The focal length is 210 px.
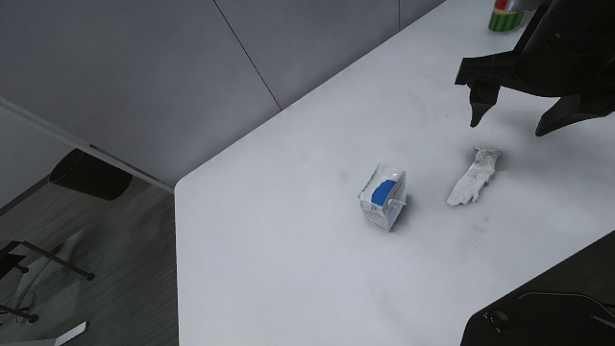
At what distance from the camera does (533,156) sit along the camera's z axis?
322 millimetres

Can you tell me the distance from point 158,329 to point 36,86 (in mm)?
1440

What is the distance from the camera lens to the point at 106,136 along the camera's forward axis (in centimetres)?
47.3

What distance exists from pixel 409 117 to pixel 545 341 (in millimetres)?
783

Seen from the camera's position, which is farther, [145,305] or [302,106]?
[145,305]

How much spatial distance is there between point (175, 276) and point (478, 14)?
1.889 metres

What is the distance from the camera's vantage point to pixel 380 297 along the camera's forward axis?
304 mm

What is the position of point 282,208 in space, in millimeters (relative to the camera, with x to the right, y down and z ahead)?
(-52, 74, 443)

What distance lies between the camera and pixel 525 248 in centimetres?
27.4

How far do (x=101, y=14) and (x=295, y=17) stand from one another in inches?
13.64

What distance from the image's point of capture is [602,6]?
0.435 feet

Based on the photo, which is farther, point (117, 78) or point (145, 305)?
point (145, 305)

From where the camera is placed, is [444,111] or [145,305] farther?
[145,305]

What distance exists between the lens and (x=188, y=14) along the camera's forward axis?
393 millimetres

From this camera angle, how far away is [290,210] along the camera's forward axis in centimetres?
43.4

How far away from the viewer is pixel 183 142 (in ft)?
1.827

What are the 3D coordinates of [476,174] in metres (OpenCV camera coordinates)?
(0.258, 0.002, 0.322)
